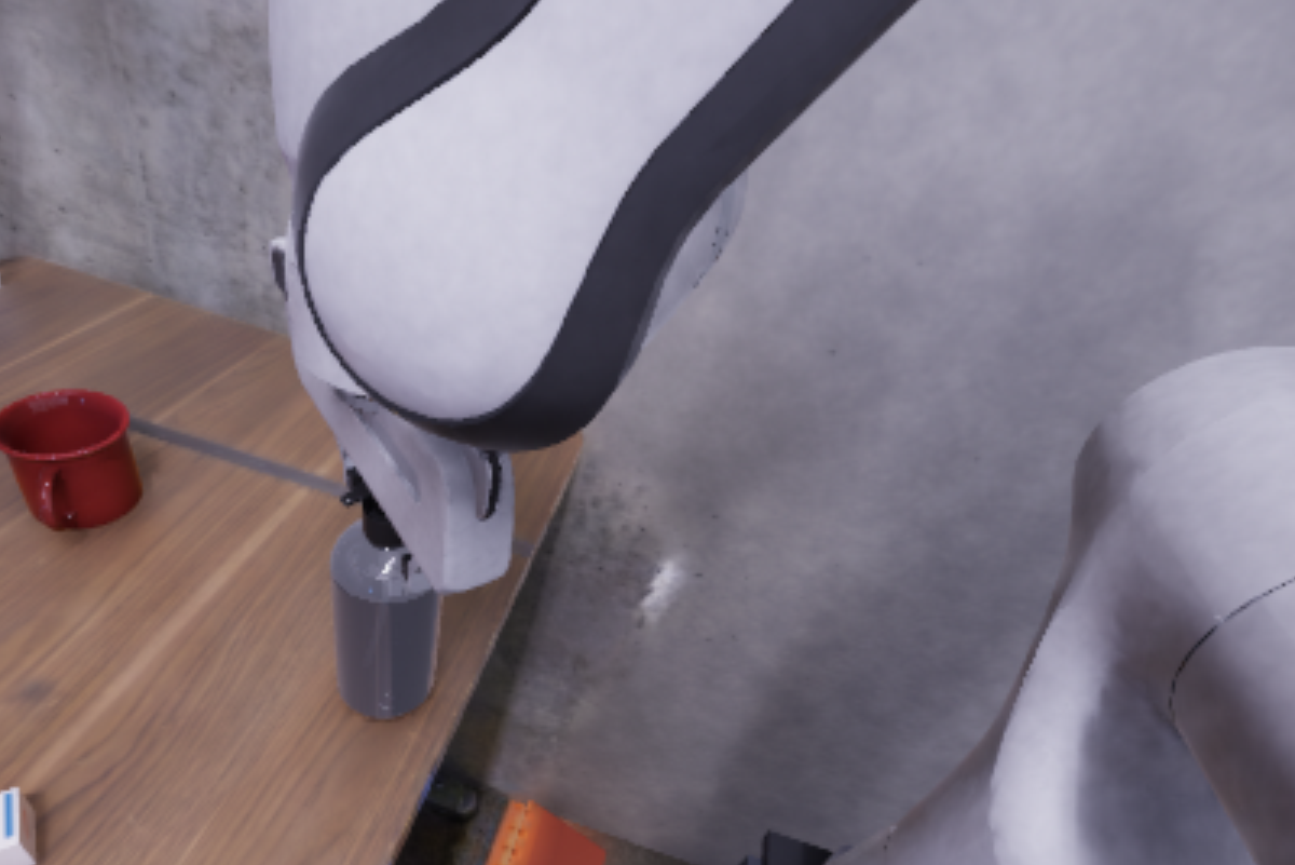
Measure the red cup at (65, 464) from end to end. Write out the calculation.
Physical span ≈ 11.5 cm
Edge pixels: (52, 392), (78, 531)
Span in the image = √((78 − 52)² + (531 − 392)²) = 141 px
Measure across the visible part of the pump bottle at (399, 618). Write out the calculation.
Physical span ≈ 6.5 cm
Edge pixels: (333, 618), (440, 618)
Span in the image = 440 − 333 = 107 px
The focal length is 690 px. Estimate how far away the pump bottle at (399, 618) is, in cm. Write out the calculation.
Distance from the camera = focal length × physical span / span in the image = 690 × 6.5 / 107 = 41.9 cm
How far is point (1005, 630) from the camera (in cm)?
84.4
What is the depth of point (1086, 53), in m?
0.520
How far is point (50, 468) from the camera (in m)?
0.512
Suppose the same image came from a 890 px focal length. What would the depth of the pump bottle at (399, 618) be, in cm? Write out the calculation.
Distance from the camera = focal length × physical span / span in the image = 890 × 6.5 / 107 = 54.1 cm
